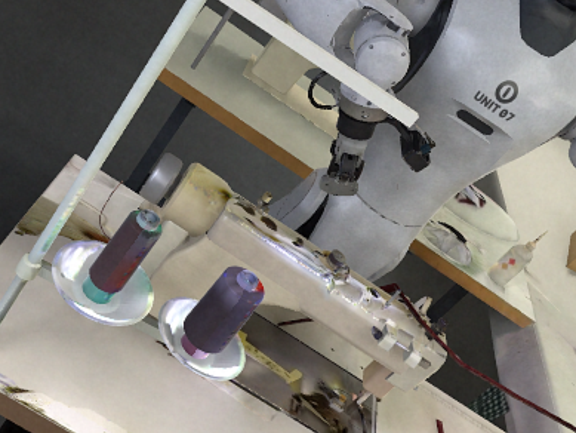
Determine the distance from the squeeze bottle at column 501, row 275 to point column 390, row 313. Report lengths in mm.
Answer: 976 millimeters.
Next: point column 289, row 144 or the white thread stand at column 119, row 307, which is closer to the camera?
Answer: The white thread stand at column 119, row 307.
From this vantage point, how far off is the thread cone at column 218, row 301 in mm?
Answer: 871 millimeters.
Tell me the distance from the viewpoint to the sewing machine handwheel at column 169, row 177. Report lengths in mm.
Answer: 1107 millimeters.
